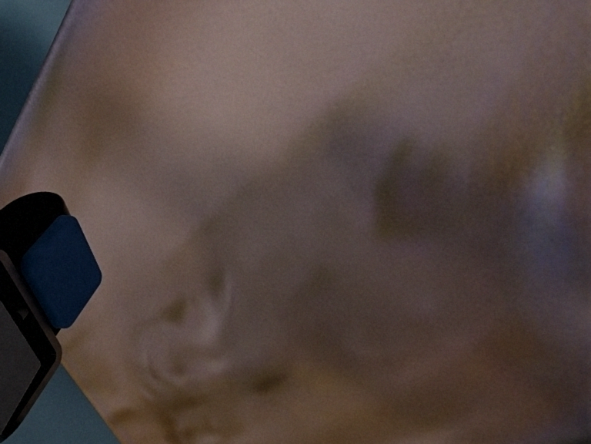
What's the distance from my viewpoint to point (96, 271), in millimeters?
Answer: The depth is 131 millimeters.
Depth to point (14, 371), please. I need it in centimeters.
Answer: 10.9 centimeters from the camera.
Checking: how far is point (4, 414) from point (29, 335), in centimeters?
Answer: That's roughly 1.9 centimeters.
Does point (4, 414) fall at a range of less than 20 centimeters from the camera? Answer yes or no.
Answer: Yes.
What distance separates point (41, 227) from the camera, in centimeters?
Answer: Point (41, 227) sits about 11.7 centimeters away.
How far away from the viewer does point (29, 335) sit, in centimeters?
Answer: Close to 12.0 centimeters.
